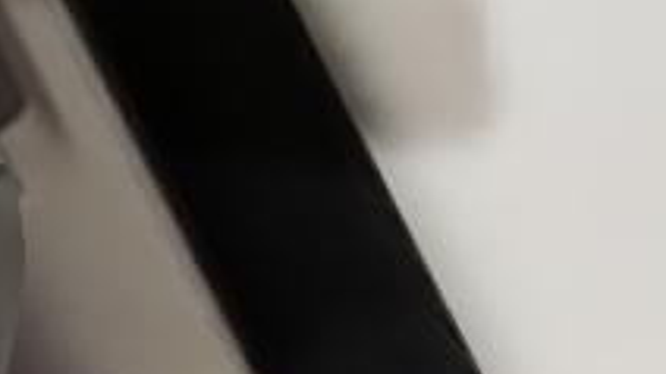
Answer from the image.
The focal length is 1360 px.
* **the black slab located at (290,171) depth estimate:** 211 mm
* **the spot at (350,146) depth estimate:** 208 mm
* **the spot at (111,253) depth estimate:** 201 mm
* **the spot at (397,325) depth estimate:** 209 mm
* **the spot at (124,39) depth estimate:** 214 mm
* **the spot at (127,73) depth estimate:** 215 mm
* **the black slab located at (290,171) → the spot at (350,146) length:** 10 mm
